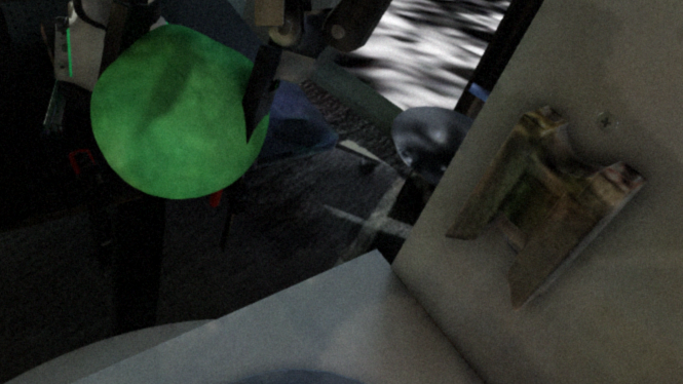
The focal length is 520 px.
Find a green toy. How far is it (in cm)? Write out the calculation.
Location: (184, 119)
Opposite edges: (100, 76), (257, 155)
Size in pixels = √((257 - 100)² + (155 - 76)²) = 176 px
True size ≈ 6.1 cm
Depth = focal length · true size / size in pixels = 520 · 6.1 / 176 = 18.0 cm
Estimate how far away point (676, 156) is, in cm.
17.8
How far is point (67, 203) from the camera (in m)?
0.677
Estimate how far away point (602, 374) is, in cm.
21.7
